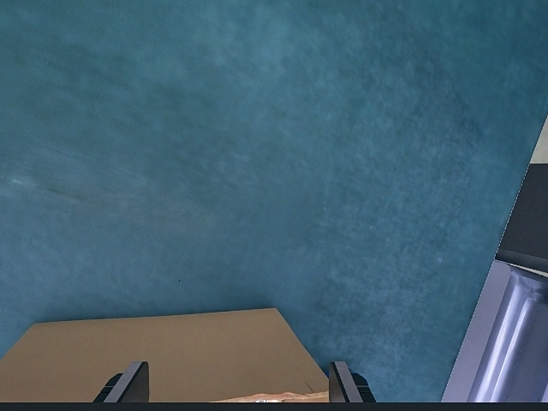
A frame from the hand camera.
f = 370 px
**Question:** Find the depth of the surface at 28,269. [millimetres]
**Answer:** 321 mm or so.

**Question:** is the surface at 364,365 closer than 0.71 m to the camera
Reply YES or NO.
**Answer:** YES

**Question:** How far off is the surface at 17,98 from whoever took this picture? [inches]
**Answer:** It's about 12.1 in away.

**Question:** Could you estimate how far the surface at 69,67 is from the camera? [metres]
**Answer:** Maybe 0.318 m.

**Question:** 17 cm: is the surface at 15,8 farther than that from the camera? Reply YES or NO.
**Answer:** YES

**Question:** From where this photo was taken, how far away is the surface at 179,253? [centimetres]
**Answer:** 35.8 cm or so.

